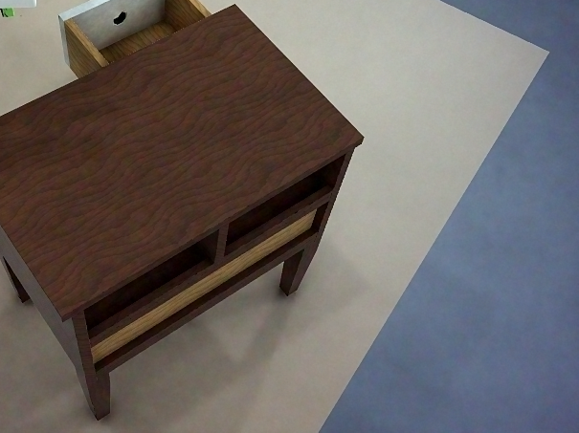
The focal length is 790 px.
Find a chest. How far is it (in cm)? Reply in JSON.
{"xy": [212, 180], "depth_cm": 50.0}
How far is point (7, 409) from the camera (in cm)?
65.2
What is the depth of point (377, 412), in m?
1.59
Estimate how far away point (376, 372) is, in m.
1.63
